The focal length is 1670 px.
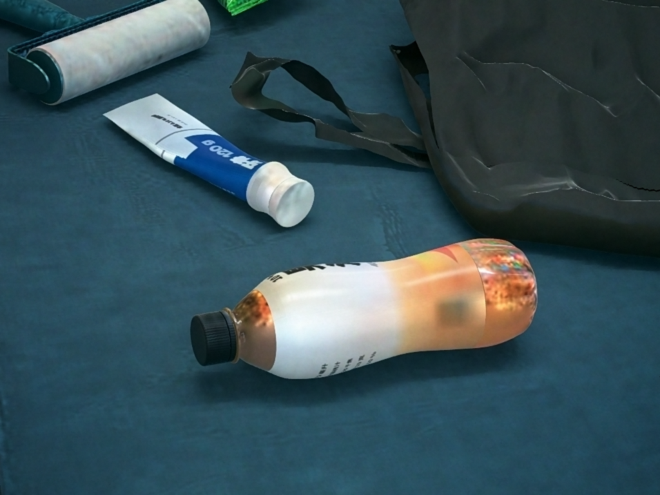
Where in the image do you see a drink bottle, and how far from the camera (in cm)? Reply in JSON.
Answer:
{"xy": [363, 330], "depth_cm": 96.7}

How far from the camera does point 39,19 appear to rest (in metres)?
1.333

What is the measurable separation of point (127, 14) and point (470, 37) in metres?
0.269

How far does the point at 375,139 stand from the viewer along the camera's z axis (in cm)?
123.0

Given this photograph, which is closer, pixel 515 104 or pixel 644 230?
pixel 644 230

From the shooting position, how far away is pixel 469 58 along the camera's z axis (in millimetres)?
1249

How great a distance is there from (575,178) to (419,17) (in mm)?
194

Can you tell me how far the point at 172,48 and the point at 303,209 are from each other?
0.797 ft

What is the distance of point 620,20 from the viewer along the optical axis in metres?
1.305

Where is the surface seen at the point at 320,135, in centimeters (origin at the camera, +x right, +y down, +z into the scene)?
(-0.7, -8.1, 121.0)

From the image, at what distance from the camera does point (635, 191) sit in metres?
1.195

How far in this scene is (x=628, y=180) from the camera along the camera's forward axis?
1.201 m

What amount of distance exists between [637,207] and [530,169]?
0.089 meters

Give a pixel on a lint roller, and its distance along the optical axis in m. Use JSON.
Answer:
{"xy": [142, 44], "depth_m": 1.288}

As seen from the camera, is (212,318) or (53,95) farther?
(53,95)

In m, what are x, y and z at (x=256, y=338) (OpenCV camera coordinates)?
(-0.042, 0.052, 0.956)

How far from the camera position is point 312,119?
120.3 cm

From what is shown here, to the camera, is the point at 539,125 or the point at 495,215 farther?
the point at 539,125

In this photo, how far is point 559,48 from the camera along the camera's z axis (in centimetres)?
129.2
